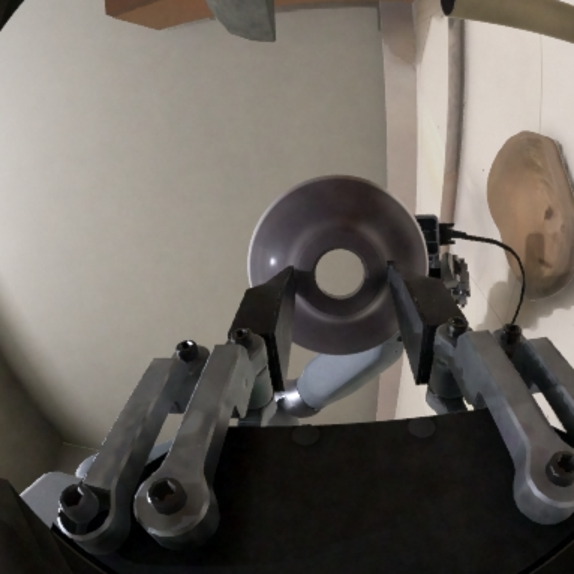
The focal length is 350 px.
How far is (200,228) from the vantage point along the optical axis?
4.059 ft

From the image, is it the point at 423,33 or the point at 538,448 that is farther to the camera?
the point at 423,33

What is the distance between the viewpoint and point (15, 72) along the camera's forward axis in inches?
35.95

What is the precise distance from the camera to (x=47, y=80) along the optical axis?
94.3 cm

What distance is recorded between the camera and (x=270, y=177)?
3.669 ft

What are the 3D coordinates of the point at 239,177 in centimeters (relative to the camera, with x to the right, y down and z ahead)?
(-16.5, -37.0, 112.6)

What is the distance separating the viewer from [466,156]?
0.627m

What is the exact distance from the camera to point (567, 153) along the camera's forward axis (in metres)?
0.302

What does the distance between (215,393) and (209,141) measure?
1156mm

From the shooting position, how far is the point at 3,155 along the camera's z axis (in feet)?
3.617

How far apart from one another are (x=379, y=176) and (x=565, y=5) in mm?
1058

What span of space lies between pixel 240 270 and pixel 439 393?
126.1 centimetres

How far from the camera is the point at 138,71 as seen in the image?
94.1cm

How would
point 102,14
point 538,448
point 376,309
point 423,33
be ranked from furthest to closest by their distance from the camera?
1. point 102,14
2. point 423,33
3. point 376,309
4. point 538,448

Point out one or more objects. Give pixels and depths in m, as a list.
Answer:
- long thin rod [453,114]: 0.599 m

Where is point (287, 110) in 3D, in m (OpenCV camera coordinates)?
(-0.006, -0.557, 0.995)

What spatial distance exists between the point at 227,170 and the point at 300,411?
0.849 meters

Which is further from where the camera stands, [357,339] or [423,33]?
[423,33]
